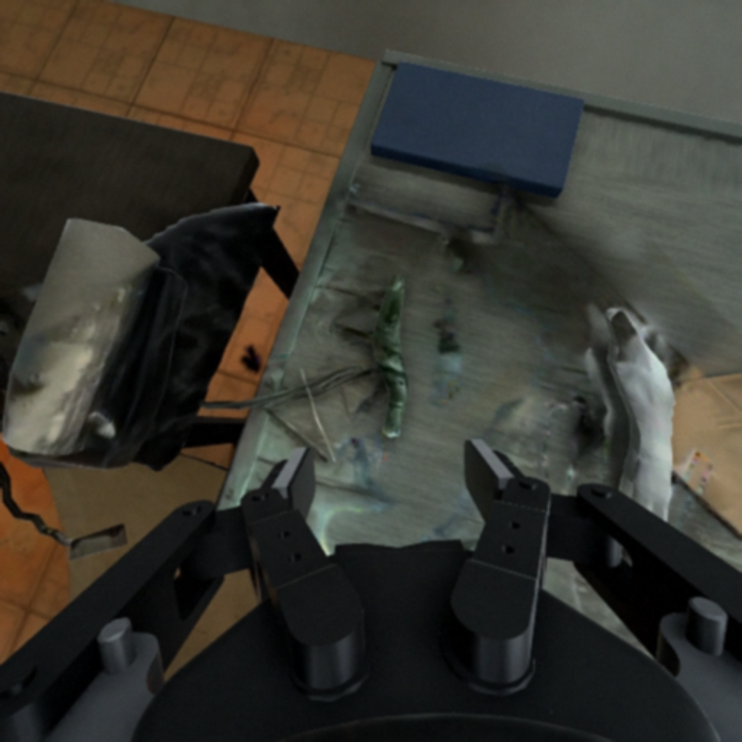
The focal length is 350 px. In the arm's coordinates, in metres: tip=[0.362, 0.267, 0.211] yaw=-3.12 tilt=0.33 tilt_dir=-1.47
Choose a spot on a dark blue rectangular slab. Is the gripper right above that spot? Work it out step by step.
Dark blue rectangular slab: at (454, 126)
Going straight down, the gripper lands at: (389, 446)
Error right in the picture ≈ 0.075 m
Error up in the picture ≈ 0.288 m
Picture right, in the arm's axes = (cos(yaw), sin(yaw)) = (cos(-3.12), sin(-3.12)) = (-1.000, -0.022)
Picture up, in the arm's axes = (-sin(yaw), cos(yaw)) = (0.022, -1.000)
Move = error right · picture right + error up · picture up = 0.075 · (-1.000, -0.022) + 0.288 · (0.022, -1.000) = (-0.069, -0.290) m
Goal = tip + move = (0.362, 0.267) + (-0.069, -0.290) = (0.293, -0.023) m
Length of the move = √((-0.069)² + (-0.290)²) = 0.298 m
Lined up (within 0.02 m)? 0.298 ≥ 0.02, so no
